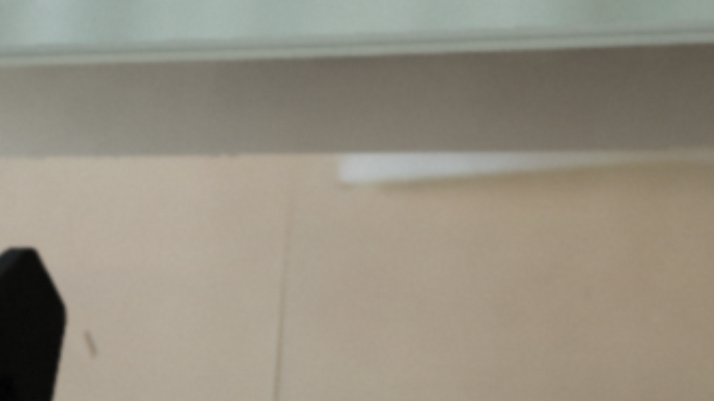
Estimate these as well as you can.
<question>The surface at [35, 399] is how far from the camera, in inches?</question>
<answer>Around 4.1 inches.</answer>
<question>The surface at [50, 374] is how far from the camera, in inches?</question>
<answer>Around 4.3 inches.</answer>
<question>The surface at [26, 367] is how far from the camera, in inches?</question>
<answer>Around 4.0 inches.</answer>
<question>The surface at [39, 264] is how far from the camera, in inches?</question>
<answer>Around 4.2 inches.</answer>
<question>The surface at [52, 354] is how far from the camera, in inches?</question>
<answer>Around 4.3 inches.</answer>
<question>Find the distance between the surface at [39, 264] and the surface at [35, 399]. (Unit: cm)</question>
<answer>Around 1.7 centimetres.</answer>
